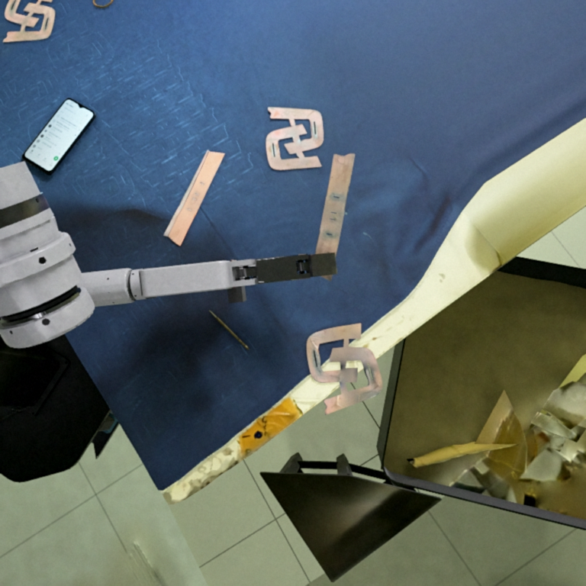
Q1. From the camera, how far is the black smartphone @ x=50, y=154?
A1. The black smartphone @ x=50, y=154 sits about 96.2 cm away.

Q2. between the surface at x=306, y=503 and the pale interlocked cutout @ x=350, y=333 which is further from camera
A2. Probably the surface at x=306, y=503.

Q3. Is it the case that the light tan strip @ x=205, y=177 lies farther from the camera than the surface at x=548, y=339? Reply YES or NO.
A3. NO.

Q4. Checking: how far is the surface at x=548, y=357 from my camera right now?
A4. 118.1 cm.

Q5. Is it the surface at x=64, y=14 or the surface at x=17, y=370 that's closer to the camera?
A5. Should be the surface at x=64, y=14.

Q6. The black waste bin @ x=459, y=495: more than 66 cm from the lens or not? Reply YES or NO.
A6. YES.

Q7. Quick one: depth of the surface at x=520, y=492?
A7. Estimated at 111.9 cm.

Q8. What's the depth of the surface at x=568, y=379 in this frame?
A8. About 116.4 cm.

